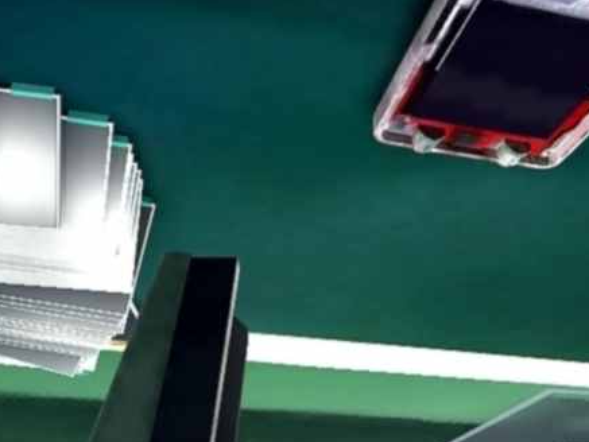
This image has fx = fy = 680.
<question>hey which is further back, the spot at pixel (x=274, y=125) or the spot at pixel (x=343, y=306)</question>
<answer>the spot at pixel (x=343, y=306)</answer>
<question>Could you estimate how far the spot at pixel (x=147, y=117) is from the camera (centimeters)?</question>
<answer>approx. 19.8cm</answer>
<question>how far is it the spot at pixel (x=367, y=77) to the spot at pixel (x=541, y=170)
Use centimeters.</question>
<answer>approx. 7.5cm</answer>
<question>What's the depth to the spot at pixel (x=228, y=372) (centimeters)?</question>
<answer>approx. 11.3cm</answer>
<question>Compute the depth of the spot at pixel (x=108, y=131) in camera coordinates. Use centimeters.</question>
<answer>approx. 19.8cm</answer>
<question>Hey, which is nearer the camera, the spot at pixel (x=541, y=170) or the spot at pixel (x=367, y=77)?</question>
<answer>the spot at pixel (x=367, y=77)</answer>
<question>Please determine how far apart the spot at pixel (x=343, y=306) and the spot at pixel (x=108, y=131) are. Use centimeters.</question>
<answer>approx. 16.4cm</answer>
